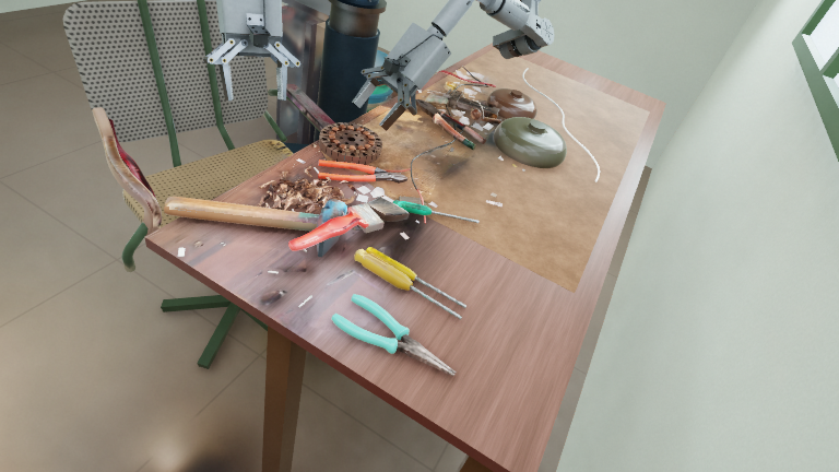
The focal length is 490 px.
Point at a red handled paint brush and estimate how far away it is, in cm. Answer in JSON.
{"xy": [379, 211], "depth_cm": 82.1}
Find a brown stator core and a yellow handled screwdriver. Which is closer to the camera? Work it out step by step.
Brown stator core: at (364, 144), depth ≈ 99.5 cm
Yellow handled screwdriver: at (399, 279), depth ≈ 73.8 cm
Comparison: 73.8 < 99.5
Closer to the camera: yellow handled screwdriver
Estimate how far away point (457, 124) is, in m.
1.177
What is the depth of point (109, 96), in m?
1.179
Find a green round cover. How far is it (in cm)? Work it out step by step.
Location: (550, 144)
Edge pixels: (495, 130), (565, 154)
Apparent span = √((565 - 495)² + (154 - 130)²) = 74 px
True span ≈ 17.3 cm
Depth = focal length × true span / apparent span = 490 × 17.3 / 74 = 114.6 cm
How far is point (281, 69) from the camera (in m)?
0.848
